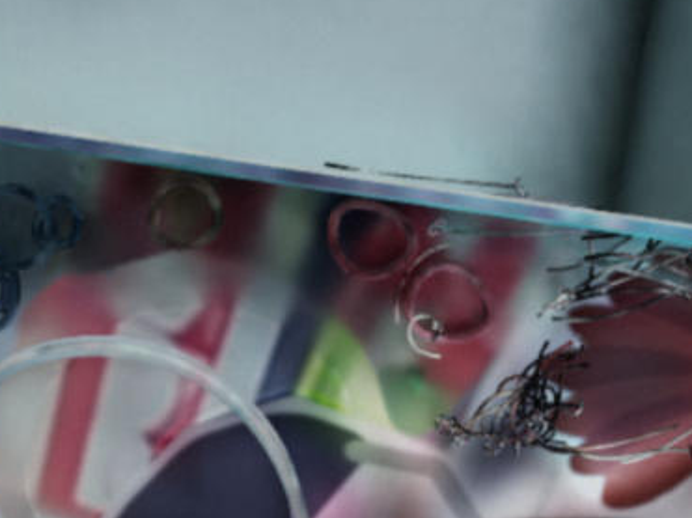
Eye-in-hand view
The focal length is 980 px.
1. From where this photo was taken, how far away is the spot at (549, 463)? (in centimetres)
21.2 cm
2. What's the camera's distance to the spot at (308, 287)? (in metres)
0.203 m
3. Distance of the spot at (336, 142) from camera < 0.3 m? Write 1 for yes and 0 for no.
1
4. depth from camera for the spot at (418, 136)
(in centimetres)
19.7 cm
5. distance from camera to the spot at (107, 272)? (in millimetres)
199 mm
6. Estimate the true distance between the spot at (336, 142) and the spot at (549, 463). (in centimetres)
8.2 cm
